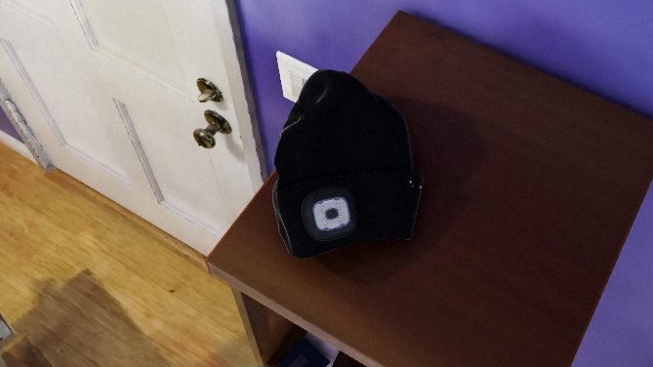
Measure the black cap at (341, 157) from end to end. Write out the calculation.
True size ≈ 19.6 cm
Endpoints: (325, 68), (357, 242)
Apparent size = √((357 - 325)² + (242 - 68)²) = 177 px
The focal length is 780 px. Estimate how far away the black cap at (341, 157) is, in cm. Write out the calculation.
Depth = focal length × true size / apparent size = 780 × 19.6 / 177 = 86.4 cm
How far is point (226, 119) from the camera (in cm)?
159.9
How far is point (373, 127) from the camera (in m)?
0.837
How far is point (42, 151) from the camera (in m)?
2.515
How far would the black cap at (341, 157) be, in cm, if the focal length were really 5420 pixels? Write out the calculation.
Depth = focal length × true size / apparent size = 5420 × 19.6 / 177 = 600.2 cm
